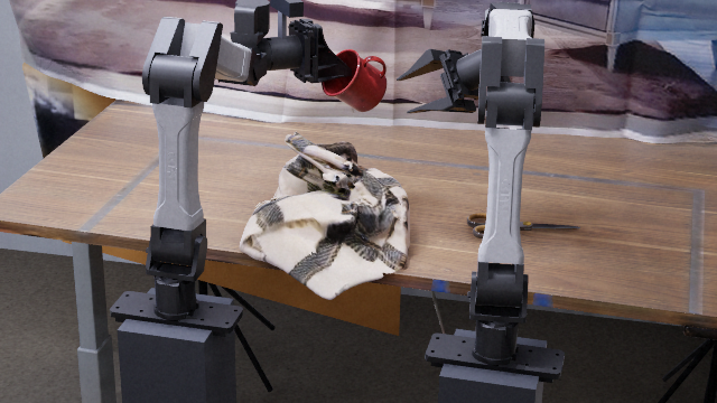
Input: Estimate, in the real 3D scene, the distance from the red cup at 351,88 to the spot at 323,340.
Output: 5.0 feet
Input: The spot at 36,325 to the spot at 105,134, how far?
Output: 3.9 feet
Input: So how far away from us is the spot at 105,134 in this picture?
Output: 9.1 feet
